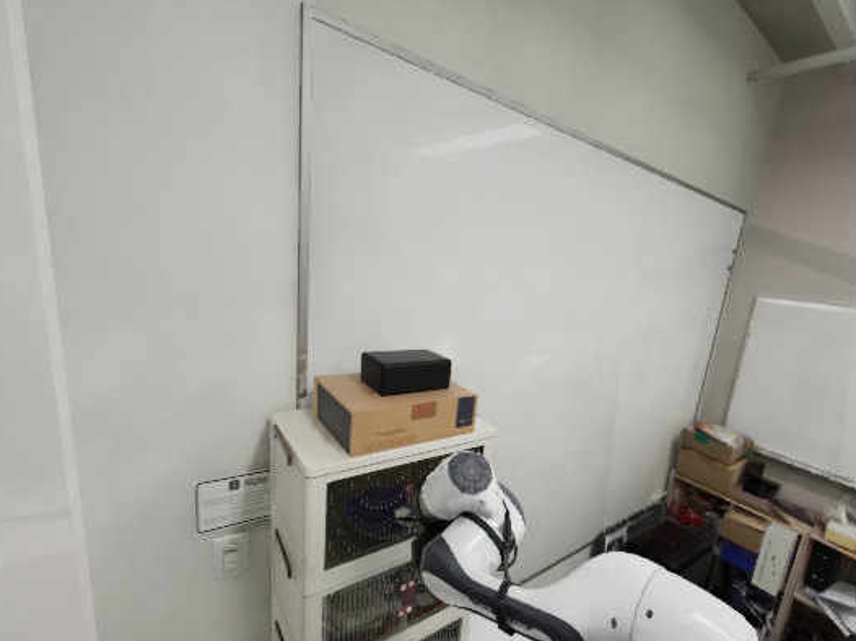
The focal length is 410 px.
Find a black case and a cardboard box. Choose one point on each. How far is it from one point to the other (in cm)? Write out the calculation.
Black case: pixel (414, 368), depth ≈ 92.0 cm
Cardboard box: pixel (451, 412), depth ≈ 94.9 cm
Gap across the image ≈ 13.1 cm
Depth gap = 94.9 − 92.0 = 2.9 cm
Distance = √(gap across the image² + depth gap²) = √(13.1² + 2.9²) = 13.4 cm
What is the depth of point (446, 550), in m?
0.583
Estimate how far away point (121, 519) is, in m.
0.861
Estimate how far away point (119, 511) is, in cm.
85.6
